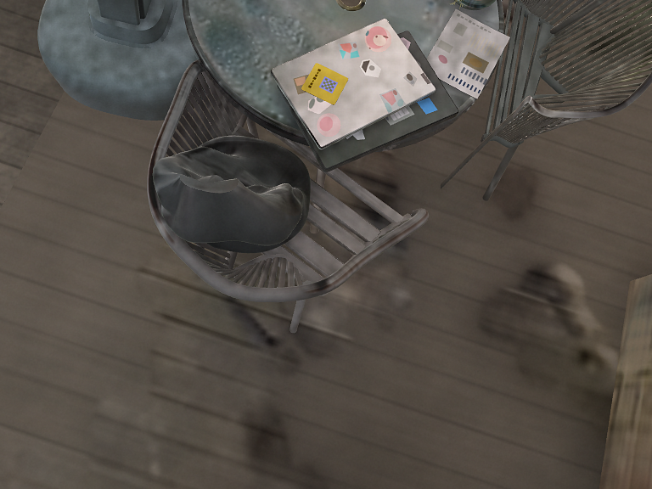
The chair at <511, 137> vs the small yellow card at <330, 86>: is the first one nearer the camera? no
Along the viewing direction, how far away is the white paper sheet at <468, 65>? 134 centimetres
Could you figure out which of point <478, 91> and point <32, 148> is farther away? point <32, 148>
